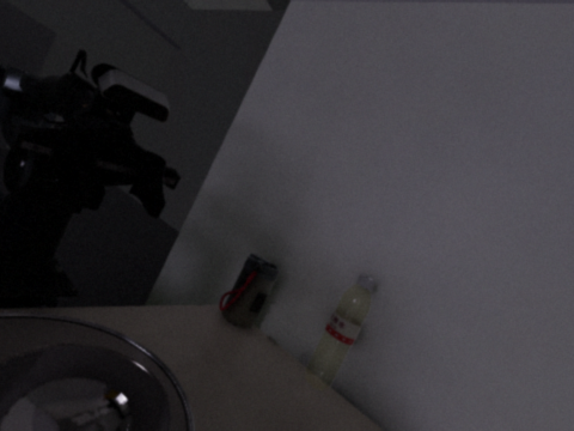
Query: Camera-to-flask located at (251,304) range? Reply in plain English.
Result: It's about 653 mm away.
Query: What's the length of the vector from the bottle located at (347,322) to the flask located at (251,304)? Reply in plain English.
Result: I'd say 203 mm.
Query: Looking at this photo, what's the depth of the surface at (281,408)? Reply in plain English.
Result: The depth is 462 mm.
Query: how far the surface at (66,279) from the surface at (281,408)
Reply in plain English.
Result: Looks like 372 mm.
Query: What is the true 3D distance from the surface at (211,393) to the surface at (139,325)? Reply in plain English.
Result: About 163 mm.
